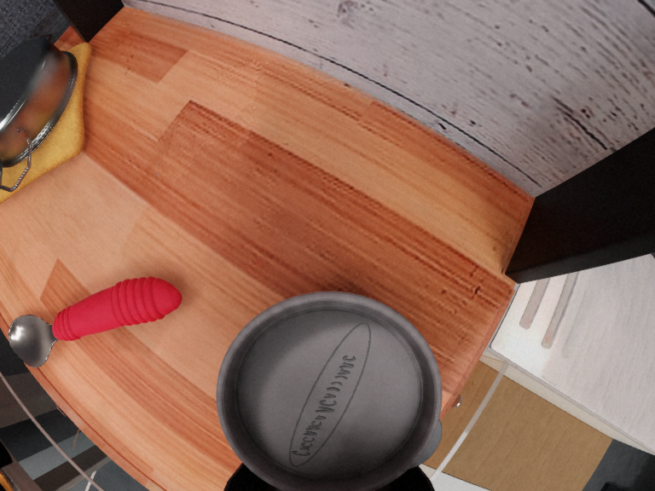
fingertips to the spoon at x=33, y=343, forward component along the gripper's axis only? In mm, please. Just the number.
22
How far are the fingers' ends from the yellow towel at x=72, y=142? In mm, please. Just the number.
221
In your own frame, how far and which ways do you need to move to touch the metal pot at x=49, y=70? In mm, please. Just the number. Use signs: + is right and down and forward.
(-178, -200, +15)
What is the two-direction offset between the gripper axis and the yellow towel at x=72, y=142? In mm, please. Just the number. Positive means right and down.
(-158, -151)
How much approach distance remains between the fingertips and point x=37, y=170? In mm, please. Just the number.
32
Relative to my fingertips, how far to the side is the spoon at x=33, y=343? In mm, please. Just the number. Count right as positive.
-186
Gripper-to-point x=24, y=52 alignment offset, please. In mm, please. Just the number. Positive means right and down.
(-212, -223)
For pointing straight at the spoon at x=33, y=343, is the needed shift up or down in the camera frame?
up
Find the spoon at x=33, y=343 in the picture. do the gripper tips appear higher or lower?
lower
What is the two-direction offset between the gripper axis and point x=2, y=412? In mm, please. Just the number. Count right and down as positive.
(-330, +81)
